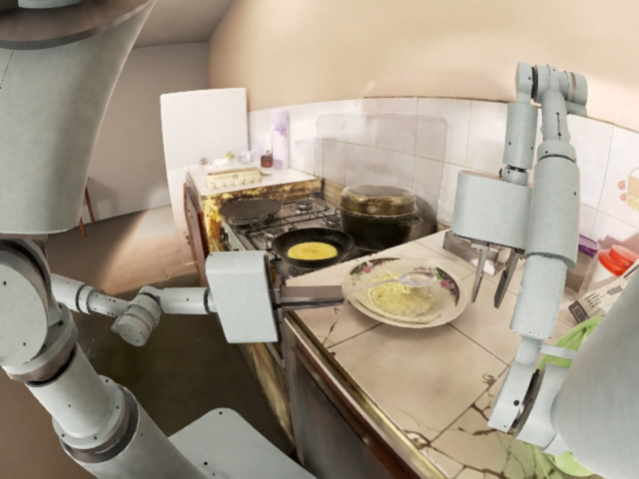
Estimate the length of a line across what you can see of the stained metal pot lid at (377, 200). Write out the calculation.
Physical size ≈ 22.2 cm
Edge pixels: (340, 200), (415, 200)
Size in the image = 415 - 340 = 75 px
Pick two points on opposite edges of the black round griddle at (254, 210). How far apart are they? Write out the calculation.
Physical size ≈ 26.7 cm
Edge pixels: (218, 213), (281, 208)
Size in the image = √((281 - 218)² + (213 - 208)²) = 63 px
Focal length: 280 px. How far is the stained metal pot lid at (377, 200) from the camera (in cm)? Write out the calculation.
Distance = focal length × physical size / size in the image = 280 × 22.2 / 75 = 82.9 cm
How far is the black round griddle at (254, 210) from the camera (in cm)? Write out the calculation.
Distance = focal length × physical size / size in the image = 280 × 26.7 / 63 = 118.7 cm
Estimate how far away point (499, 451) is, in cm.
20.8
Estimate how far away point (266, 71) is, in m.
1.79
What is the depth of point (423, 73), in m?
0.76
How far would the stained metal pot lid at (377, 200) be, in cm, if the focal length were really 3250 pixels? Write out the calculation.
Distance = focal length × physical size / size in the image = 3250 × 22.2 / 75 = 962.0 cm
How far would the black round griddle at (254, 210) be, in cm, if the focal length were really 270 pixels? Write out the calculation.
Distance = focal length × physical size / size in the image = 270 × 26.7 / 63 = 114.4 cm
